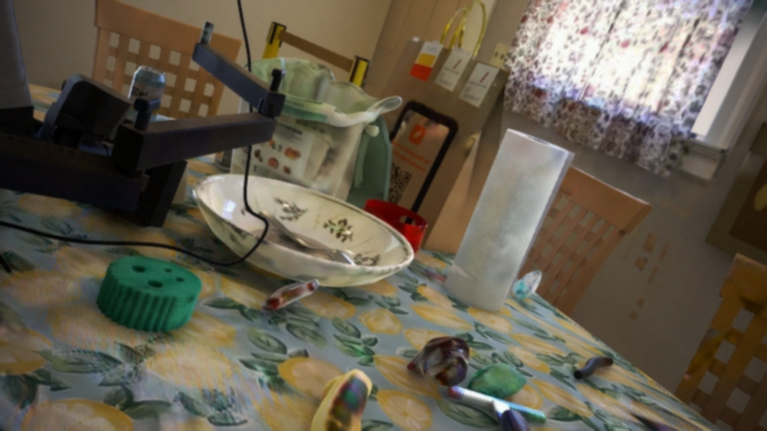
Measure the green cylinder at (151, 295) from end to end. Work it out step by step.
Physical span ≈ 9.3 cm
Edge pixels: (103, 278), (192, 311)
Span in pixels = √((192 - 103)² + (311 - 278)²) = 95 px
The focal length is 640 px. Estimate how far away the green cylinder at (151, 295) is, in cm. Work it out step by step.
Depth = focal length · physical span / span in pixels = 640 · 9.3 / 95 = 62.7 cm
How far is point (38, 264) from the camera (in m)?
0.685
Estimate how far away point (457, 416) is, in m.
0.689
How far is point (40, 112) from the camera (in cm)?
122.7
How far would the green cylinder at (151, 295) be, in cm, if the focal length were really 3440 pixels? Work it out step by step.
Depth = focal length · physical span / span in pixels = 3440 · 9.3 / 95 = 336.8 cm
